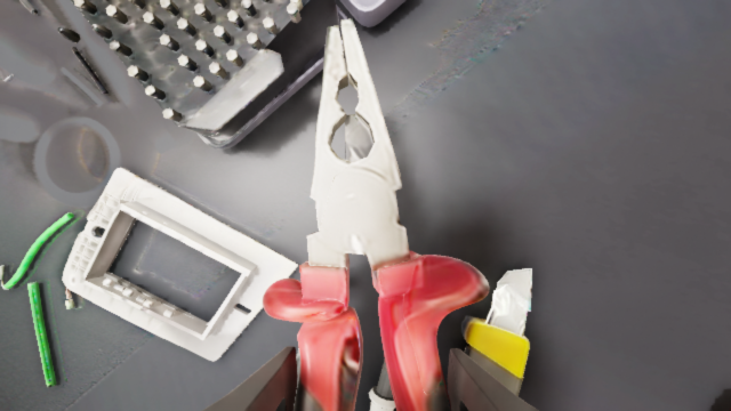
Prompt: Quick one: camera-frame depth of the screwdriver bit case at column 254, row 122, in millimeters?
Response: 169 mm

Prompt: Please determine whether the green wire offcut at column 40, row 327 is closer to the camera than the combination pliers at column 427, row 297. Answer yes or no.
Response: No

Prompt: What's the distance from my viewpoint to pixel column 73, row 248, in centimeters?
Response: 17.8 cm

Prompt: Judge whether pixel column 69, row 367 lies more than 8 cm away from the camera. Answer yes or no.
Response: Yes

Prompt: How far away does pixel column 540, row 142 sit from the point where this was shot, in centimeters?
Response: 17.7 cm

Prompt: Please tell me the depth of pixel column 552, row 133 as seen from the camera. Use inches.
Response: 7.0 in

